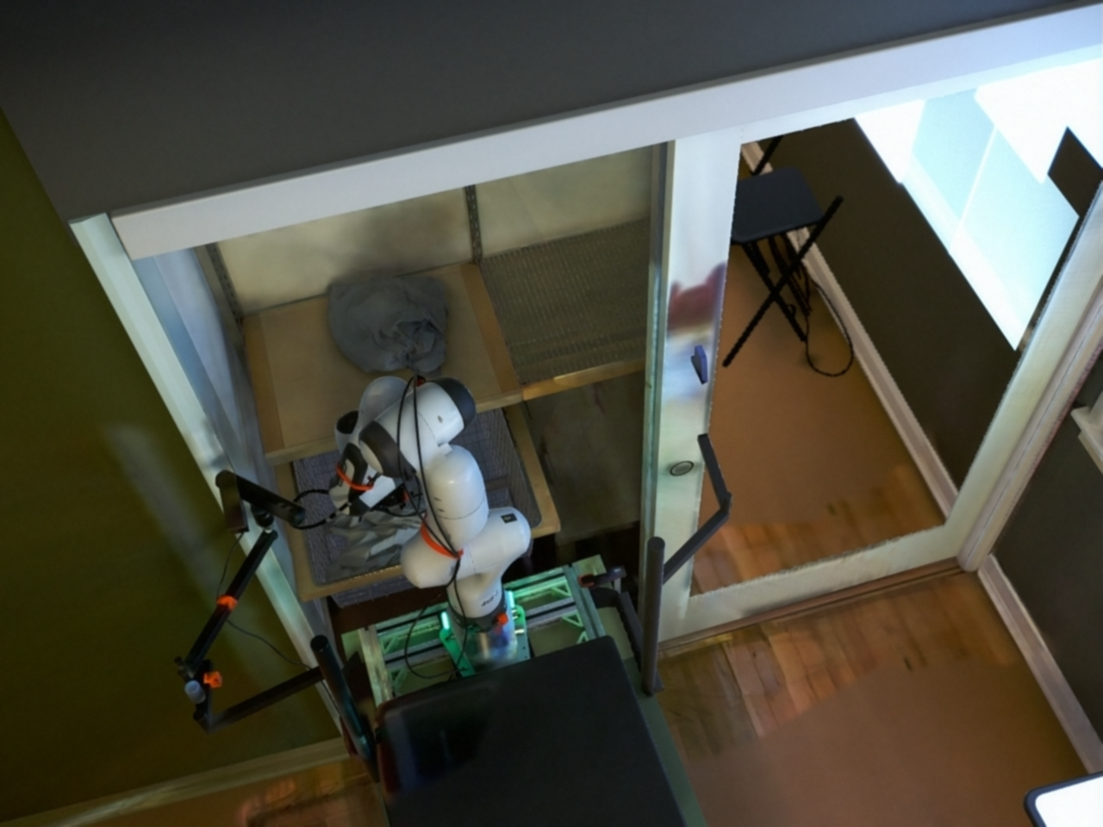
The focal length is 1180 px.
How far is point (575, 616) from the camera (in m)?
2.584
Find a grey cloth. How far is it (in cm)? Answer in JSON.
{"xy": [412, 334], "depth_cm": 269.2}
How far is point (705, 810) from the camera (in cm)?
319.0
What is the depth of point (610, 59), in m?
1.660
